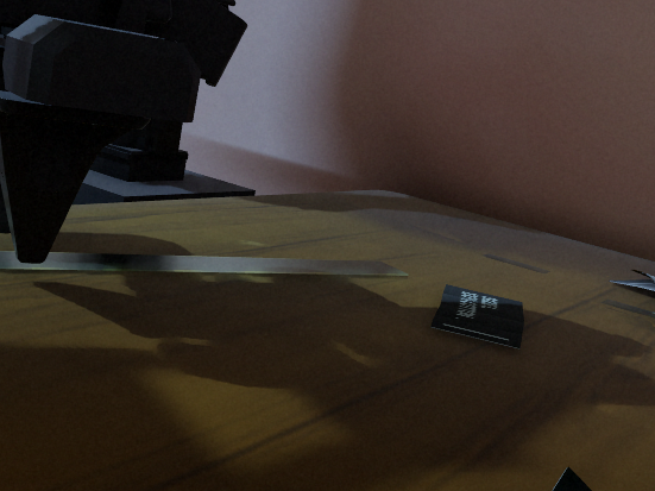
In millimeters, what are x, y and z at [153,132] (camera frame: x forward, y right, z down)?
(674, -123, -80)

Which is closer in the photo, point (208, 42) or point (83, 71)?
point (83, 71)

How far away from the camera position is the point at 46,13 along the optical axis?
36.6 centimetres

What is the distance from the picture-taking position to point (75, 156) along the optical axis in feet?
1.238

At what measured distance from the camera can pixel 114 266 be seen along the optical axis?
0.432m

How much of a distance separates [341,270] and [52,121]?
0.620 feet

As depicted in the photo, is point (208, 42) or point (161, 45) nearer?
point (161, 45)

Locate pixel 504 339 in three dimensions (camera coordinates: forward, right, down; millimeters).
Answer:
(435, 79, 42)

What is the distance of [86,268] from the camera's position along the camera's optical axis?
1.383 feet

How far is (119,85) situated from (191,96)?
2.8 cm

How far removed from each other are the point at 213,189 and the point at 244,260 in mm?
223

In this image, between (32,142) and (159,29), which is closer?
(32,142)

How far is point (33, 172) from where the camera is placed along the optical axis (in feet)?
1.220

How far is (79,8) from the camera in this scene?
0.372 metres

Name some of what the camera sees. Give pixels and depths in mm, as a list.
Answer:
- black tag (468,308): 477 mm
- ruler (234,265): 475 mm

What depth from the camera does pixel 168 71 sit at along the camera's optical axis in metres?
0.330

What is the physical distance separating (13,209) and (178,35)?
0.101 m

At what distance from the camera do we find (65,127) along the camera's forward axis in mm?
374
